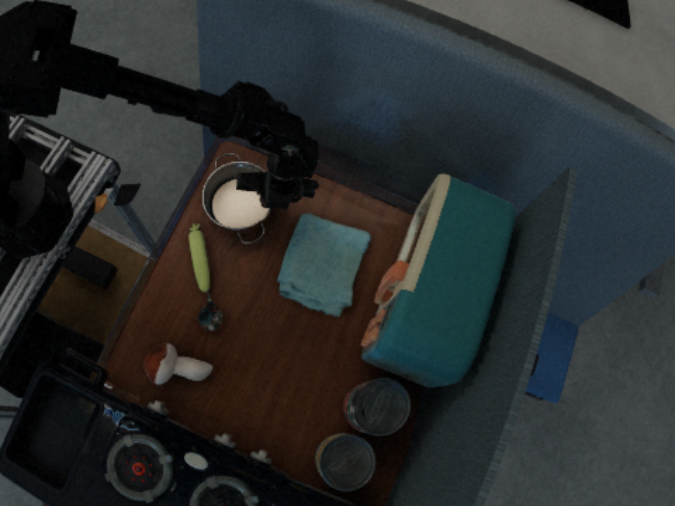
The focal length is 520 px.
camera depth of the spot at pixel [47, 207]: 60.0 cm
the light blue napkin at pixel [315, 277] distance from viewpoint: 67.5 cm
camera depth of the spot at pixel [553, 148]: 62.8 cm
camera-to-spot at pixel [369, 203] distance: 72.7 cm
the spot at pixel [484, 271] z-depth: 54.5 cm
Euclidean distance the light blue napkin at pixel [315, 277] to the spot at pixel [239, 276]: 10.0 cm
